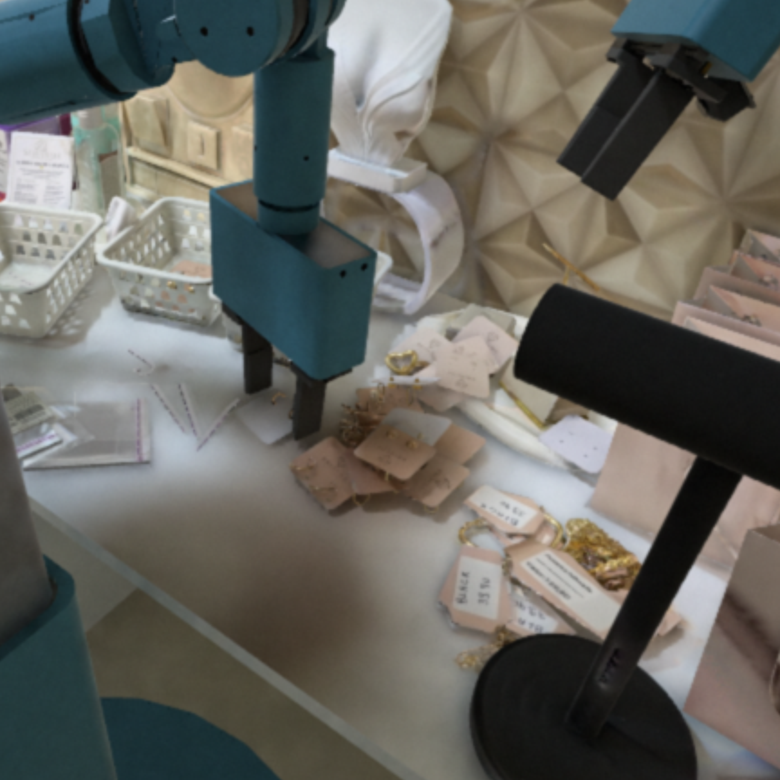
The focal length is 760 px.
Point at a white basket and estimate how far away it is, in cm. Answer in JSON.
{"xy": [26, 315], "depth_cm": 67.0}
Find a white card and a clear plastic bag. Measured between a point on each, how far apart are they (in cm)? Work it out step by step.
White card: pixel (262, 421), depth ≈ 61.3 cm
Clear plastic bag: pixel (100, 416), depth ≈ 59.1 cm
Offset in the image plane ≈ 12.5 cm
Depth offset = 61.3 - 59.1 = 2.2 cm
Straight-line distance = sqrt(offset in the image plane^2 + depth offset^2) = sqrt(12.5^2 + 2.2^2) = 12.7 cm
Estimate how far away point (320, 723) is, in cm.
122.0
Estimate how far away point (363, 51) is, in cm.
64.5
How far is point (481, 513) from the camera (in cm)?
54.1
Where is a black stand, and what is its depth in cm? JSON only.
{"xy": [622, 775], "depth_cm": 38.9}
